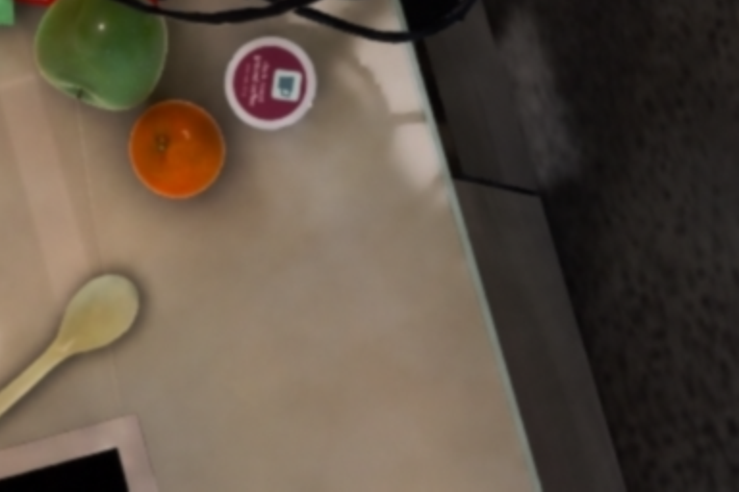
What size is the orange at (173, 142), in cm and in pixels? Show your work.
Actual span ≈ 5.3 cm
Endpoints: (155, 105), (198, 191)
Span in pixels = sqrt((198 - 155)^2 + (191 - 105)^2) = 96 px
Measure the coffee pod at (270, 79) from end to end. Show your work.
Actual span ≈ 5.0 cm
Endpoints: (270, 36), (270, 128)
Span in pixels = 128 - 36 = 92 px
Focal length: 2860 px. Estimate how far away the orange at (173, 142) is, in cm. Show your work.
Depth = focal length * actual span / span in pixels = 2860 * 5.3 / 96 = 157.9 cm
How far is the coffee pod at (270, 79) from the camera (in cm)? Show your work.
Depth = focal length * actual span / span in pixels = 2860 * 5.0 / 92 = 155.4 cm
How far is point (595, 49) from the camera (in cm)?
242.5
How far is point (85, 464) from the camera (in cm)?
234.0
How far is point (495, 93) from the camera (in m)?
2.267
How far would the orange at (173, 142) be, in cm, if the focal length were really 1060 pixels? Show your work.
Depth = focal length * actual span / span in pixels = 1060 * 5.3 / 96 = 58.5 cm
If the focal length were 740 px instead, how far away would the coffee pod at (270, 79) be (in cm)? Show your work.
Depth = focal length * actual span / span in pixels = 740 * 5.0 / 92 = 40.2 cm
